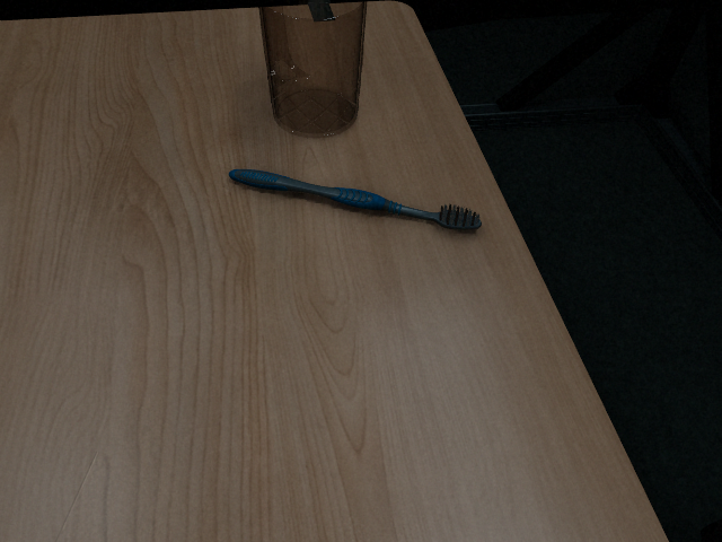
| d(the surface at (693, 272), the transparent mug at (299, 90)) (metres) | 1.111 |
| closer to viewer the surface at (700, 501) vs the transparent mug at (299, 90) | transparent mug at (299, 90) |
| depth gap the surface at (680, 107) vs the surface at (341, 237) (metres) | 1.238 |
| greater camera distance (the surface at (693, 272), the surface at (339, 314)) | surface at (693, 272) |
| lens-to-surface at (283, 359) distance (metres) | 0.345 |
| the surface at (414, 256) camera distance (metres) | 0.398 |
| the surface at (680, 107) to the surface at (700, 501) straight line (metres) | 1.128 |
